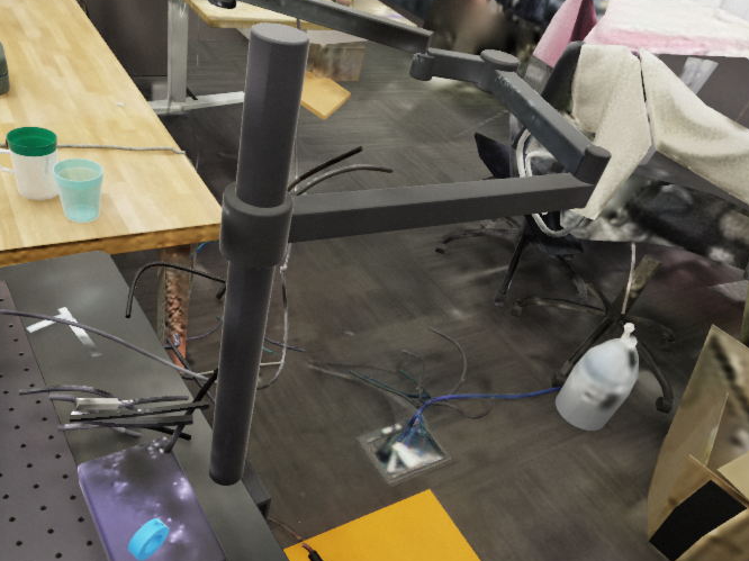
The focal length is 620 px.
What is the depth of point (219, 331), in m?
1.95
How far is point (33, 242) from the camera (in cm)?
96.5
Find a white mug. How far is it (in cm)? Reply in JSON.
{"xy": [30, 155], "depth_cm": 99.2}
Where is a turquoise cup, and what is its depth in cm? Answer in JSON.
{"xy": [80, 197], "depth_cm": 98.8}
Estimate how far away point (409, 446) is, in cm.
173.3
